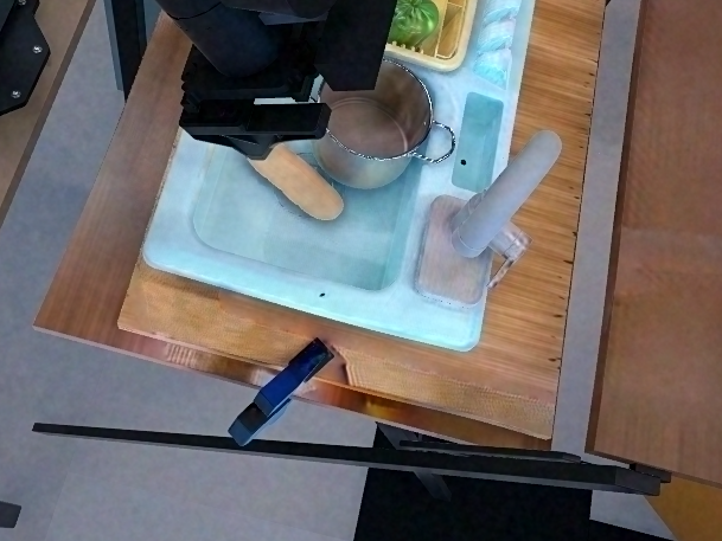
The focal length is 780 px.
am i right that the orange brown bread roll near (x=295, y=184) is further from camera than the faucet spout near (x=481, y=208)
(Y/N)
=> Y
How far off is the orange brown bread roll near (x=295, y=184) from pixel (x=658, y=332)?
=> 31.7 cm
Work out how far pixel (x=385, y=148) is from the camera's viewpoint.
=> 69.9 cm
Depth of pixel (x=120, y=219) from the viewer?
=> 66.9 cm
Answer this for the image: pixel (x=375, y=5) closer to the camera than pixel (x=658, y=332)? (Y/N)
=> Y
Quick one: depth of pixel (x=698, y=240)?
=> 67.5 cm
